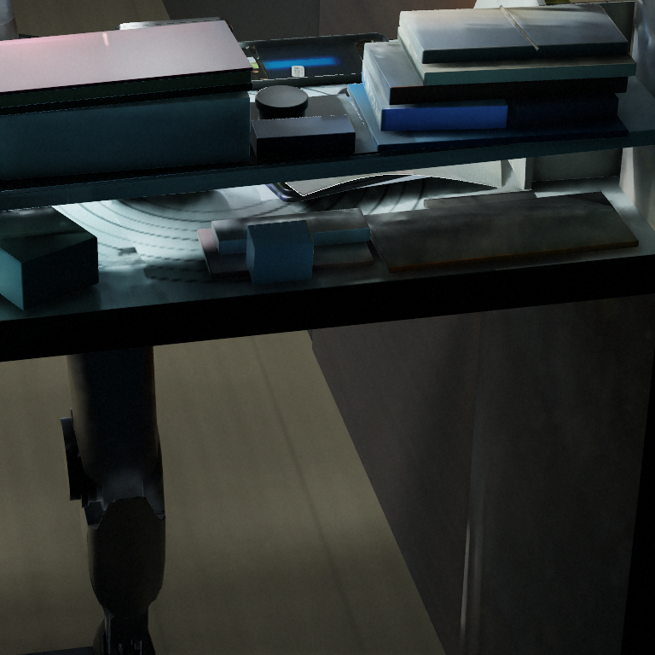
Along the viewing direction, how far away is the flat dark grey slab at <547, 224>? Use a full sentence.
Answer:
Looking through the camera, the flat dark grey slab at <547, 224> is about 5.2 ft away.
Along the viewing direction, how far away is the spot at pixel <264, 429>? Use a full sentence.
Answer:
Looking through the camera, the spot at pixel <264, 429> is about 8.9 ft away.
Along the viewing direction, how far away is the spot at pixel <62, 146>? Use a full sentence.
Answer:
Looking through the camera, the spot at pixel <62, 146> is about 4.7 ft away.
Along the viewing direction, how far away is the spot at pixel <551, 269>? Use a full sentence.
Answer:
Looking through the camera, the spot at pixel <551, 269> is about 5.1 ft away.
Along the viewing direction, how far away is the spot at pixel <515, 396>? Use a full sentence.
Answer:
Looking through the camera, the spot at pixel <515, 396> is about 6.4 ft away.
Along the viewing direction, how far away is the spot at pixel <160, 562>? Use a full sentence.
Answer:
Looking through the camera, the spot at pixel <160, 562> is about 6.9 ft away.
